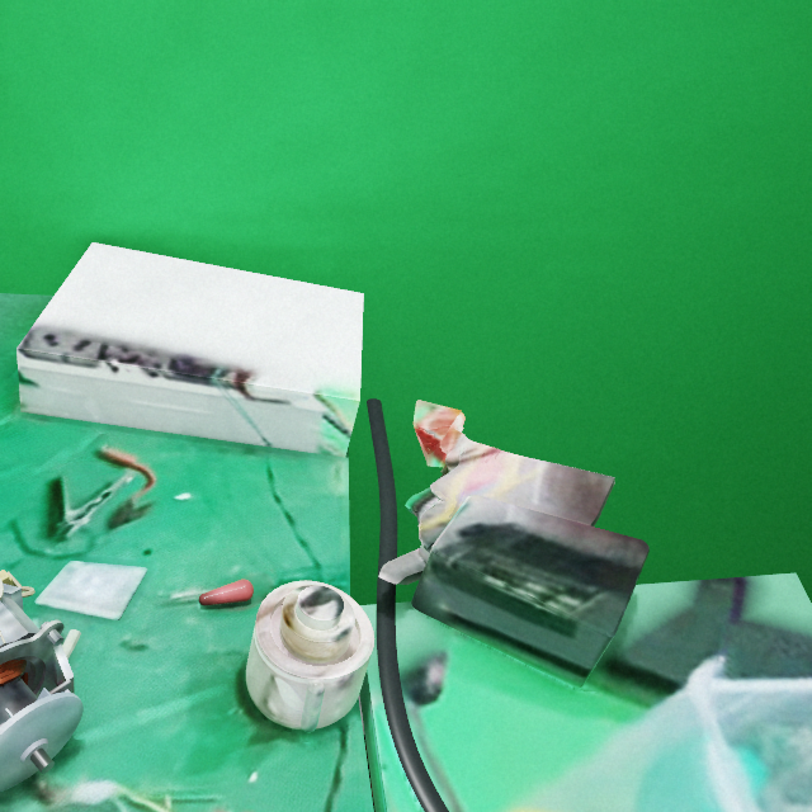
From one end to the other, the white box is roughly 24.1 cm.
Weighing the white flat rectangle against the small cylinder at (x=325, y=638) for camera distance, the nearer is the small cylinder.
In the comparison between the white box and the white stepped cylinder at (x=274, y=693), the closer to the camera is the white stepped cylinder.
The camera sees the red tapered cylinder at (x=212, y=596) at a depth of 54.3 cm.
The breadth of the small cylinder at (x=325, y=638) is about 4.0 cm.
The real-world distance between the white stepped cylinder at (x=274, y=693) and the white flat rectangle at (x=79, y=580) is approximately 15.1 cm.
